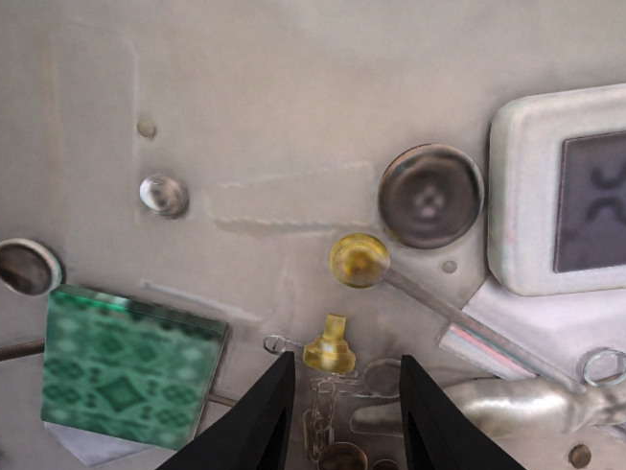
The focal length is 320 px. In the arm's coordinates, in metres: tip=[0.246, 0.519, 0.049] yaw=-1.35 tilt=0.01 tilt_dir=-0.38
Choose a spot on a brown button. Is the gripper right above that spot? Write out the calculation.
Brown button: at (335, 463)
Where the gripper would land: (347, 361)
Error right in the picture: about -0.004 m
Error up in the picture: about -0.059 m
Picture right, in the arm's axes = (cos(yaw), sin(yaw)) = (cos(-1.35), sin(-1.35)) = (0.219, -0.976)
Picture up, in the arm's axes = (-sin(yaw), cos(yaw)) = (0.976, 0.219)
Move = error right * picture right + error up * picture up = -0.004 * (0.219, -0.976) + (-0.059) * (0.976, 0.219) = (-0.058, -0.009) m
Goal = tip + move = (0.246, 0.519) + (-0.058, -0.009) = (0.188, 0.510) m
Distance to move = sqrt((-0.058)^2 + (-0.009)^2) = 0.059 m
Lined up (within 0.02 m)? 0.059 >= 0.02, so no
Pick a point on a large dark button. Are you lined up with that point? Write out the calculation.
Large dark button: at (428, 175)
Where the gripper would land: (347, 361)
Error right in the picture: about 0.023 m
Error up in the picture: about 0.059 m
Picture right, in the arm's axes = (cos(yaw), sin(yaw)) = (cos(-1.35), sin(-1.35)) = (0.219, -0.976)
Picture up, in the arm's axes = (-sin(yaw), cos(yaw)) = (0.976, 0.219)
Move = error right * picture right + error up * picture up = 0.023 * (0.219, -0.976) + 0.059 * (0.976, 0.219) = (0.063, -0.010) m
Goal = tip + move = (0.246, 0.519) + (0.063, -0.010) = (0.309, 0.509) m
Distance to move = sqrt(0.063^2 + (-0.010)^2) = 0.064 m
Lined up (within 0.02 m)? 0.064 >= 0.02, so no
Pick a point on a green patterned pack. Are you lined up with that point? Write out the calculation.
Green patterned pack: at (112, 393)
Where the gripper would land: (347, 361)
Error right in the picture: about -0.087 m
Error up in the picture: about -0.024 m
Picture right, in the arm's axes = (cos(yaw), sin(yaw)) = (cos(-1.35), sin(-1.35)) = (0.219, -0.976)
Picture up, in the arm's axes = (-sin(yaw), cos(yaw)) = (0.976, 0.219)
Move = error right * picture right + error up * picture up = -0.087 * (0.219, -0.976) + (-0.024) * (0.976, 0.219) = (-0.042, 0.080) m
Goal = tip + move = (0.246, 0.519) + (-0.042, 0.080) = (0.204, 0.599) m
Distance to move = sqrt((-0.042)^2 + 0.080^2) = 0.090 m
Lined up (within 0.02 m)? 0.090 >= 0.02, so no
